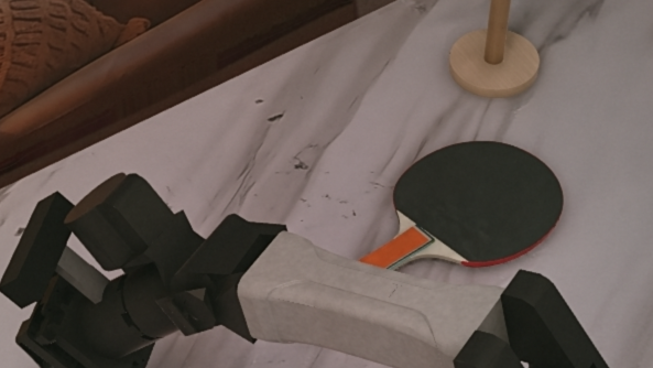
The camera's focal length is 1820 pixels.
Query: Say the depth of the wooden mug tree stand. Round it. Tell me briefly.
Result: Approximately 183 cm.
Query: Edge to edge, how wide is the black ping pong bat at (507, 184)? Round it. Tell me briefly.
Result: About 16 cm, judging by the image.
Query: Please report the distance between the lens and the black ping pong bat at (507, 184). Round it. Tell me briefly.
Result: Somewhere near 173 cm.
